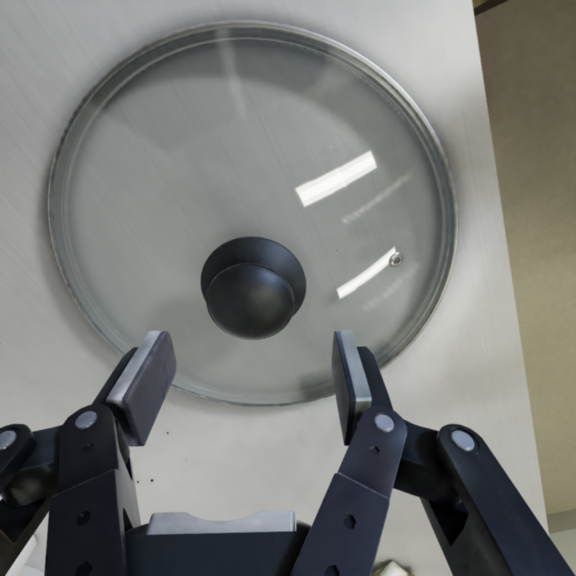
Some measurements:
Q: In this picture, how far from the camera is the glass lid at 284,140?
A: approx. 15.6cm
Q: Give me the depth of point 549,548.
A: approx. 6.2cm
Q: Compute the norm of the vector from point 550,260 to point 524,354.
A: approx. 46.9cm
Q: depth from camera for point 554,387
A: approx. 155.4cm
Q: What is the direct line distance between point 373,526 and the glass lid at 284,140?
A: approx. 15.1cm
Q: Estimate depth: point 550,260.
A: approx. 122.5cm
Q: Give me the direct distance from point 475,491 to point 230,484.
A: approx. 33.1cm
